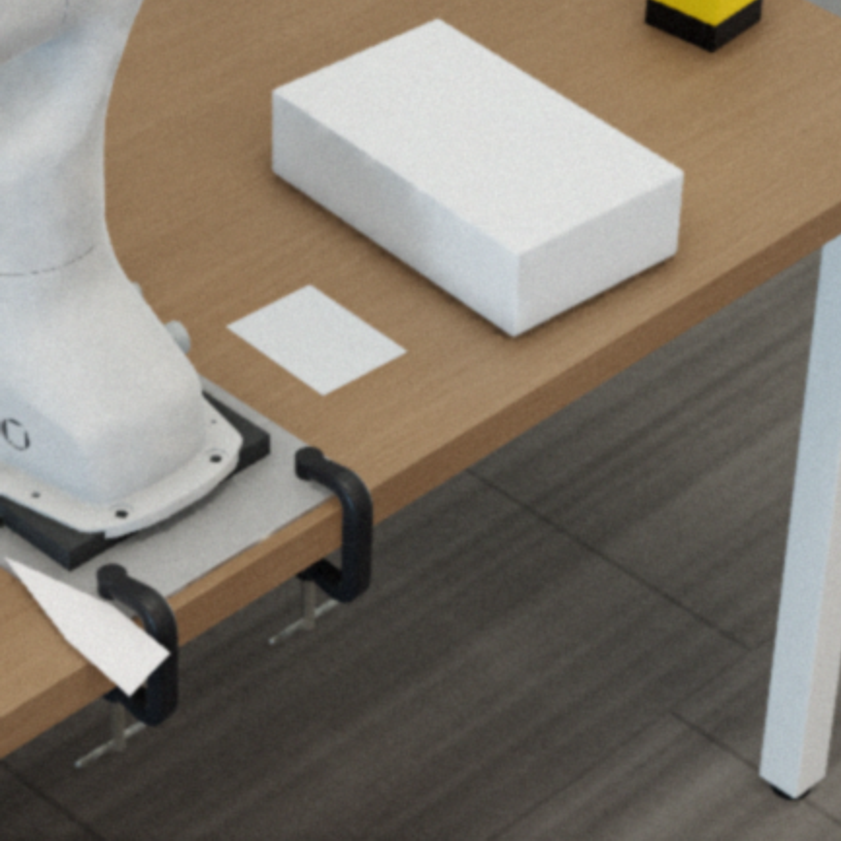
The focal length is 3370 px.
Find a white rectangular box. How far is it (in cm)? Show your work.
Position in the image: (558, 195)
Opposite edges: (310, 73), (632, 275)
Size in pixels = sqrt((632 - 310)**2 + (275 - 73)**2) = 380 px
Actual size ~ 28.2 cm
Depth = focal length * actual size / size in pixels = 3370 * 28.2 / 380 = 250.1 cm
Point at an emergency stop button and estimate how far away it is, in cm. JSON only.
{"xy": [725, 0], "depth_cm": 261.7}
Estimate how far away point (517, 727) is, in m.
3.09
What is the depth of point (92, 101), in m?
2.05
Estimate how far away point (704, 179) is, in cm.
249.8
